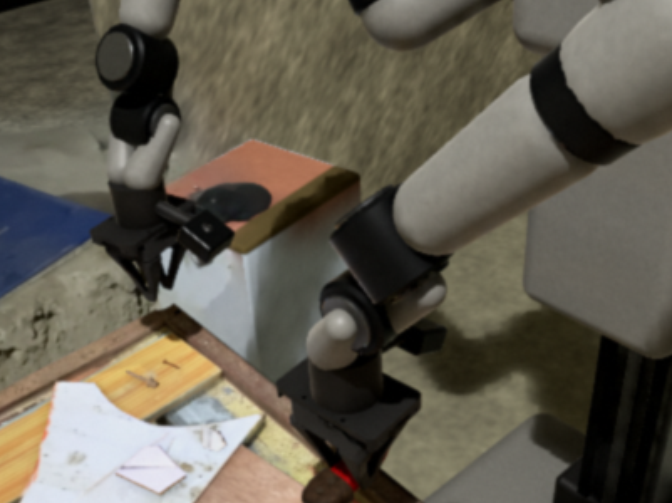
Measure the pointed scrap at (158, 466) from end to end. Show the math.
Actual size ~ 4.4 cm
Endpoints: (138, 486), (170, 456)
Apparent size = sqrt((170 - 138)**2 + (486 - 456)**2) = 44 px
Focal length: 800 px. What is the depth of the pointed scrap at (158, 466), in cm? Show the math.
Depth = focal length * actual size / apparent size = 800 * 4.4 / 44 = 80.0 cm
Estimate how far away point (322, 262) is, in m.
1.625
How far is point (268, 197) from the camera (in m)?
1.571
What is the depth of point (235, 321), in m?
1.569
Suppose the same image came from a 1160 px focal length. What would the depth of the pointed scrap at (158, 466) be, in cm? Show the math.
Depth = focal length * actual size / apparent size = 1160 * 4.4 / 44 = 116.0 cm
